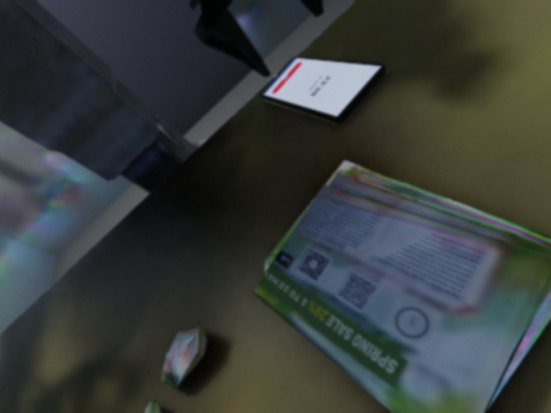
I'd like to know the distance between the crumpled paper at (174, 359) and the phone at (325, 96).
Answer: 29.3 centimetres
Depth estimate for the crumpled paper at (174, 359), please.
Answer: 23.8 centimetres
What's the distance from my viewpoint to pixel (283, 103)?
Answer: 35.5 centimetres
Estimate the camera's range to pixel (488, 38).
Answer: 25.0 centimetres
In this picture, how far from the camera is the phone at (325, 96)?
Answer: 31.5 centimetres
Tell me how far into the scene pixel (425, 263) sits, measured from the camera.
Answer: 16.4 centimetres
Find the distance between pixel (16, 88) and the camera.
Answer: 48.8 centimetres
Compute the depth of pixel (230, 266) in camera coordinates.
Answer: 27.5 centimetres
